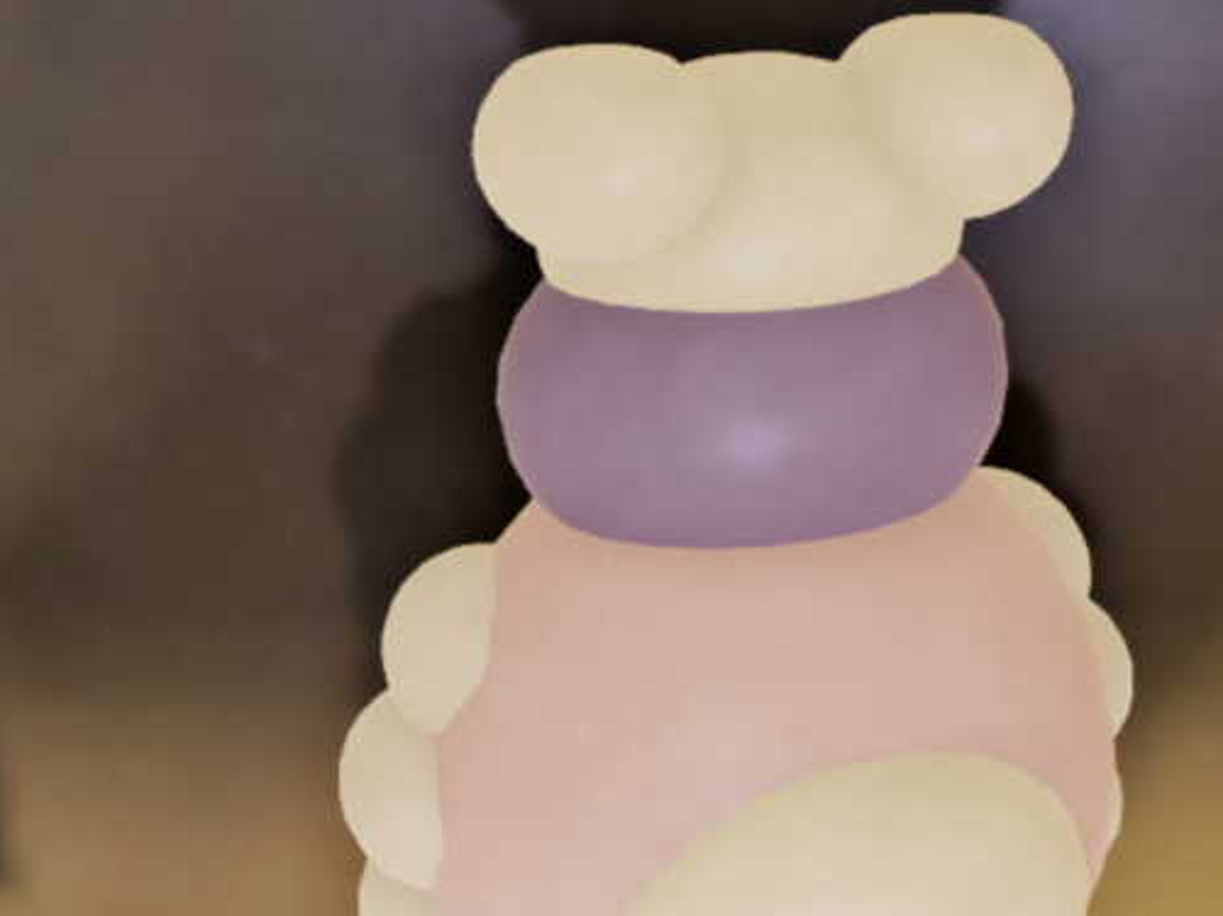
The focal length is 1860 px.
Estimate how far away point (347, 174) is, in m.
0.065
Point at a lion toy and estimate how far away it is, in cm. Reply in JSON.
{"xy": [770, 890], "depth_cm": 5.5}
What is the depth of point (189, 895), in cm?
8.3
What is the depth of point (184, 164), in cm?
6.5
